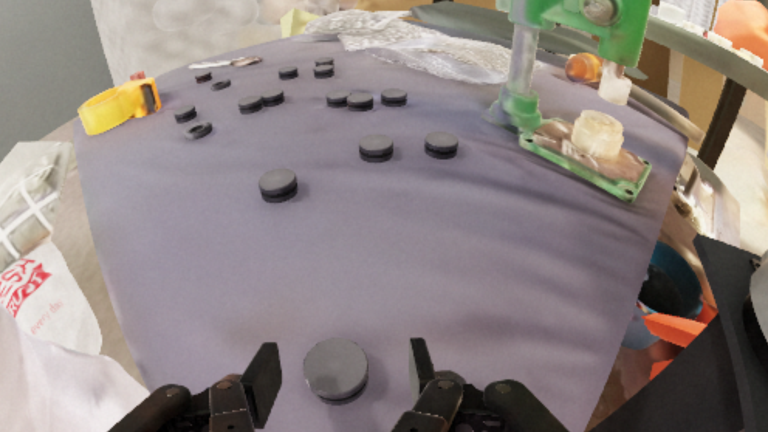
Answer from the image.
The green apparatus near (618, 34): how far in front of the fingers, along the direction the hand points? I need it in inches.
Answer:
About 5.3 inches along the axis.
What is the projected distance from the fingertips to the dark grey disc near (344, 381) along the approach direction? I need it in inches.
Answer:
0.3 inches or so.
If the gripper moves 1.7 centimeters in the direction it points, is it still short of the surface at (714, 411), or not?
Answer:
yes
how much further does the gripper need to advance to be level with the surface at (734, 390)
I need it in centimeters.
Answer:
Around 2.7 centimeters forward.
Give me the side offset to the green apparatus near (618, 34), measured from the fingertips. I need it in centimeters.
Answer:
My estimate is 24.1 centimeters right.
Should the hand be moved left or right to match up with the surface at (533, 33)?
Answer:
Going by the photo, right.
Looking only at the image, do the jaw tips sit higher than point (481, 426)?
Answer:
Yes.
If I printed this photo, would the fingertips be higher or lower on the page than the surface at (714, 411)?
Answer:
The fingertips are higher in the photo.
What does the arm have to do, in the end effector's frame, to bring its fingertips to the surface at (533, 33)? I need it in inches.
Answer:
Move the gripper 7.4 inches right, 9.9 inches up and 8.6 inches forward.
